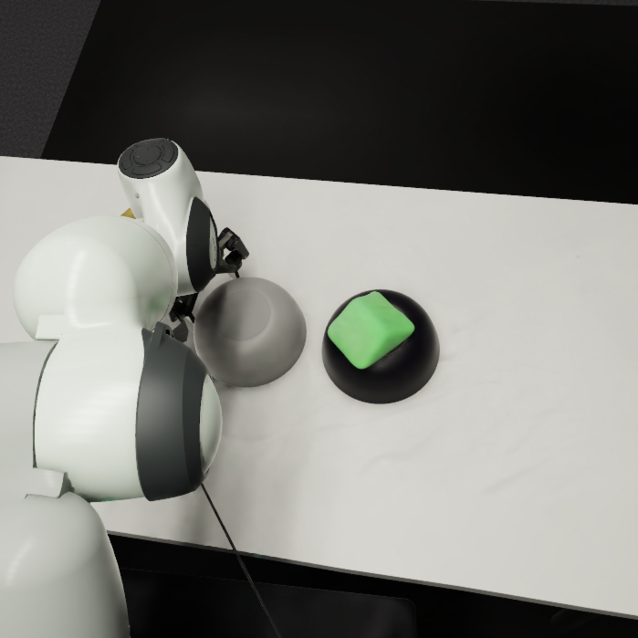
Q: Could you work out the distance between the point at (103, 319) and the green rounded square block at (370, 319)?
[A] 37.0 cm [B] 53.6 cm
A: B
Q: Could you work out the distance between the point at (205, 311) and the point at (438, 72)?
[A] 147.3 cm [B] 75.3 cm
A: A
Q: Could you work out the distance between the point at (235, 470) and the point at (562, 166)?
[A] 81.9 cm [B] 143.2 cm
A: B
Q: Could you work out the distance between the point at (568, 232) and the point at (275, 559)?
[A] 64.1 cm [B] 19.2 cm [C] 35.1 cm
A: A
